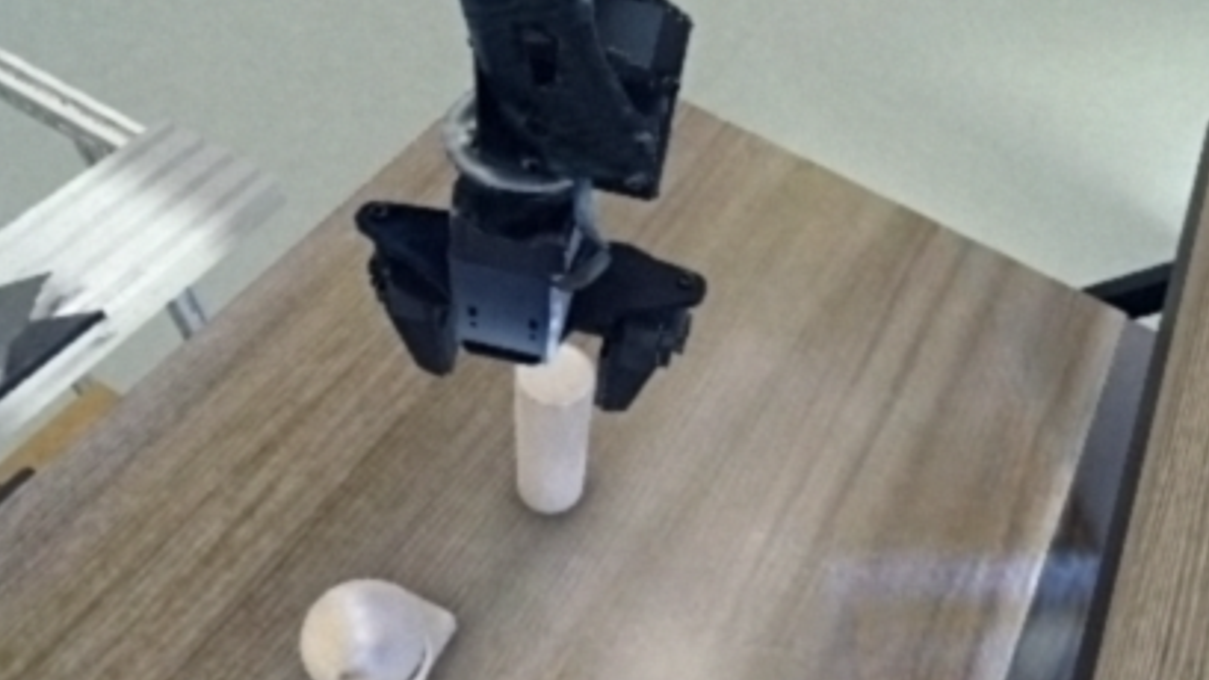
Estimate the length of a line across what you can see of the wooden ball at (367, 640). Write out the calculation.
Real size ≈ 4.1 cm
Opposite edges: (302, 640), (425, 640)
Apparent size = 425 − 302 = 123 px
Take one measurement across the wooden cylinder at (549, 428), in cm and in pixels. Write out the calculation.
Real size ≈ 2.7 cm
Opposite edges: (517, 428), (587, 428)
Apparent size = 587 − 517 = 70 px
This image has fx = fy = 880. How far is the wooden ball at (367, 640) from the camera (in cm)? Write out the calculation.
Depth = focal length × real size / apparent size = 880 × 4.1 / 123 = 29.3 cm
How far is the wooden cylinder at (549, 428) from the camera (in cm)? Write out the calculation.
Depth = focal length × real size / apparent size = 880 × 2.7 / 70 = 33.9 cm
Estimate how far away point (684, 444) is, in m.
0.429
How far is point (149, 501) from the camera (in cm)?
37.7
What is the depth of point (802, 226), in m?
0.517
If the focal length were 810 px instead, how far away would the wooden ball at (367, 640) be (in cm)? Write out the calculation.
Depth = focal length × real size / apparent size = 810 × 4.1 / 123 = 27.0 cm
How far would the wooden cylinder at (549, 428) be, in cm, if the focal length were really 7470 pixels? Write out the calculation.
Depth = focal length × real size / apparent size = 7470 × 2.7 / 70 = 288.1 cm
